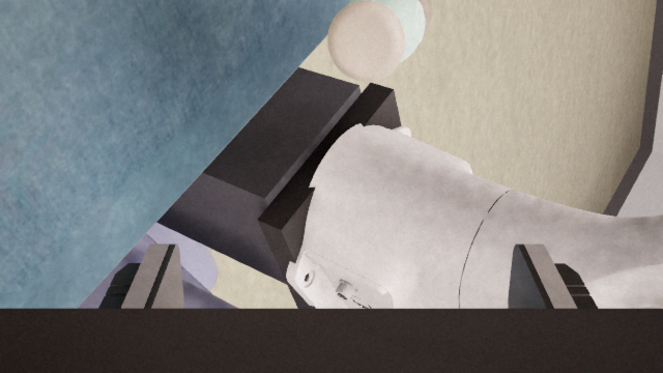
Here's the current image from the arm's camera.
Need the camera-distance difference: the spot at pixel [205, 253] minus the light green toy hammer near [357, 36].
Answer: around 81.5 cm
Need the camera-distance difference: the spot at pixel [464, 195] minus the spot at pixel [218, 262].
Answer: around -121.6 cm
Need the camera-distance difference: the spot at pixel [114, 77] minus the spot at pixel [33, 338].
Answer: around 41.3 cm
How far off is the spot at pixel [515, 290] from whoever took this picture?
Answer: around 20.0 cm
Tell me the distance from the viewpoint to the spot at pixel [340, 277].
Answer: around 66.1 cm
